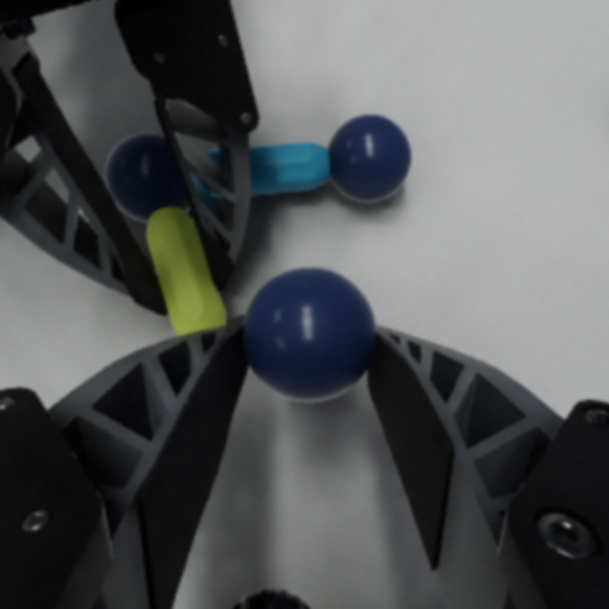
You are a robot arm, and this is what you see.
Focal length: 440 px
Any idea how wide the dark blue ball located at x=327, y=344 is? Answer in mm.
31
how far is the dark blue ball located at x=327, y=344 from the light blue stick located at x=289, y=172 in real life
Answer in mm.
94
